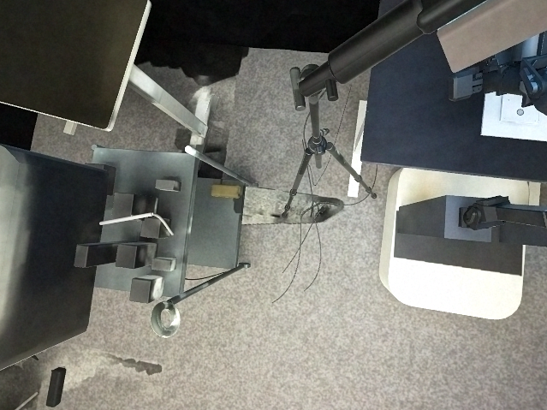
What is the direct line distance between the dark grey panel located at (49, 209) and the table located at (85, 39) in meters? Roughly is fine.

Straight line: 0.8 m.

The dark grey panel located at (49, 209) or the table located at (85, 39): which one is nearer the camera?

The dark grey panel, I think.

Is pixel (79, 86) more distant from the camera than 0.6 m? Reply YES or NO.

YES

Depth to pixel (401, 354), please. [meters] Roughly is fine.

I'd say 1.6 m.

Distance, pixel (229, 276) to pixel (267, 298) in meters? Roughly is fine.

Best guess: 0.3 m.

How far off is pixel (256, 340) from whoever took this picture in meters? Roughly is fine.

It's 1.8 m away.

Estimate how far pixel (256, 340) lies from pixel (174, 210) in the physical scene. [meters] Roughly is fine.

About 1.2 m, straight-line.

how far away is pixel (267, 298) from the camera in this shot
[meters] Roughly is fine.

I'd estimate 1.8 m.

